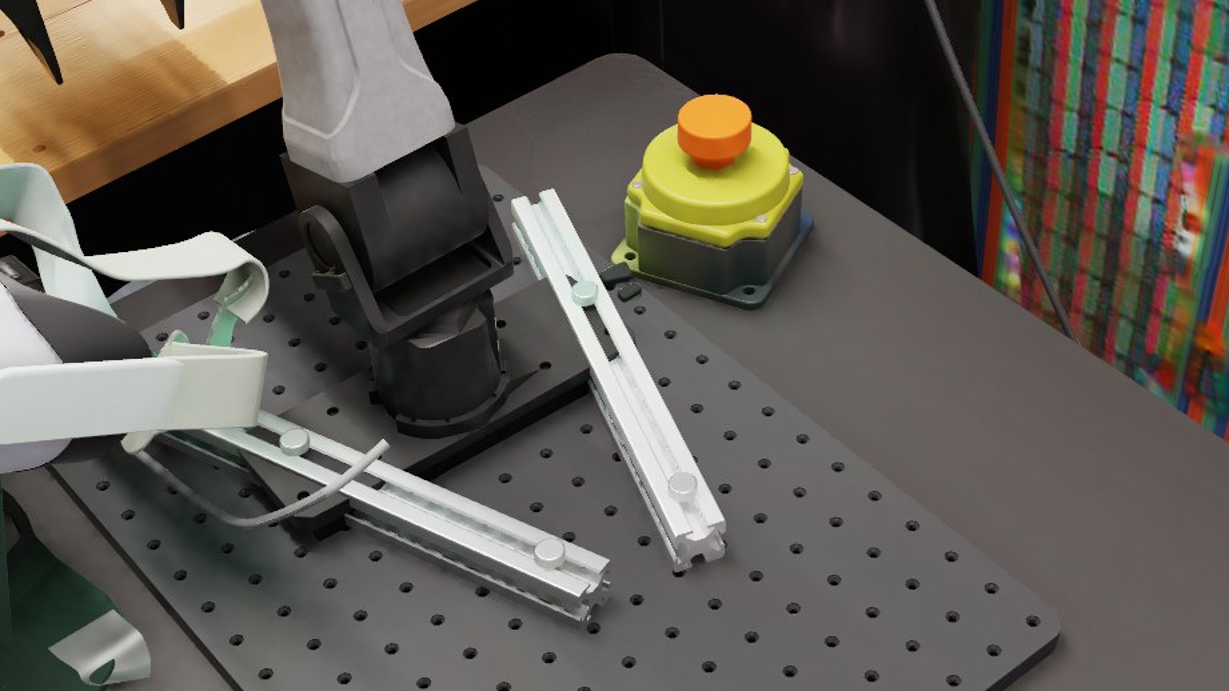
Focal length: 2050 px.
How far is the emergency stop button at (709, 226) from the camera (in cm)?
112.0
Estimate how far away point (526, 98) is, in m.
1.258
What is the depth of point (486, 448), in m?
1.018
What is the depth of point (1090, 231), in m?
1.777
